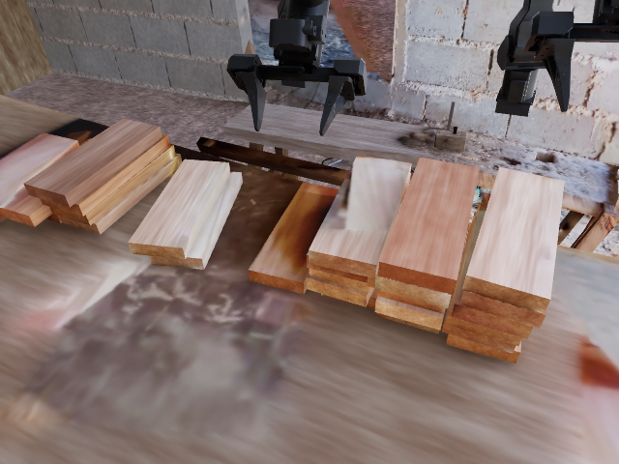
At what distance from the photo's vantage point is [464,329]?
1.610ft

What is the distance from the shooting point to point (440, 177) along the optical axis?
0.563m

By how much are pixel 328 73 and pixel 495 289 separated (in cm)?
37.1

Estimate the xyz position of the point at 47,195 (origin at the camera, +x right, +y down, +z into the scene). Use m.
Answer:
(-0.342, -0.047, 0.632)

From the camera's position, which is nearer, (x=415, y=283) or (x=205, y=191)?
(x=415, y=283)

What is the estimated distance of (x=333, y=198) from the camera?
699mm

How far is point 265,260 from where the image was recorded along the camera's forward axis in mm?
603

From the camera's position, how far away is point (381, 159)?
631 millimetres

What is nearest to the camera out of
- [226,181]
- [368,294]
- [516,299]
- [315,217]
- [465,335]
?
[516,299]

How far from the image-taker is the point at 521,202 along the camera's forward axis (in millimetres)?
523

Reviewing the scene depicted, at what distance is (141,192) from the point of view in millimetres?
736

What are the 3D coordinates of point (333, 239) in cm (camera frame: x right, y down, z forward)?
(2.5, 0.8, 51.2)

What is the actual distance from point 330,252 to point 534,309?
7.75 inches

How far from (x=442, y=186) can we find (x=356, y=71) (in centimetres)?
19.1

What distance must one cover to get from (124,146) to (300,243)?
1.003 ft

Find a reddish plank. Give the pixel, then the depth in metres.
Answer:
(421, 237), 0.482 metres

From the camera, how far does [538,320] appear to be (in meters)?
0.436

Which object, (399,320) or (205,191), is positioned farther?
(205,191)
